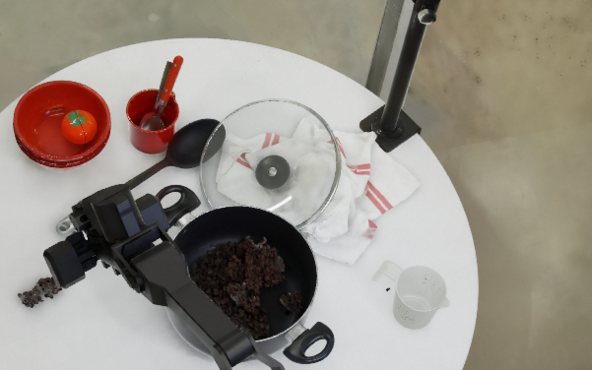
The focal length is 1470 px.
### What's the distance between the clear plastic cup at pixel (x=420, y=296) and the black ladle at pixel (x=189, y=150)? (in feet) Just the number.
1.5

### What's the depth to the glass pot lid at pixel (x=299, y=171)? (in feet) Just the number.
8.2

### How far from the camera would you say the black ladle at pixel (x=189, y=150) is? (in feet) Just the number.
8.3

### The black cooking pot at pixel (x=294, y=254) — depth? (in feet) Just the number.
7.9

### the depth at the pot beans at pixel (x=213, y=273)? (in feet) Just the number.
7.9

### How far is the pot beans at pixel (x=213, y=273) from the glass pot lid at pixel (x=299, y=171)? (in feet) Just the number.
0.8

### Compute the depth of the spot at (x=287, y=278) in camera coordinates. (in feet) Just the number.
8.0

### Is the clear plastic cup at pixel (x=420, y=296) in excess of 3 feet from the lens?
yes

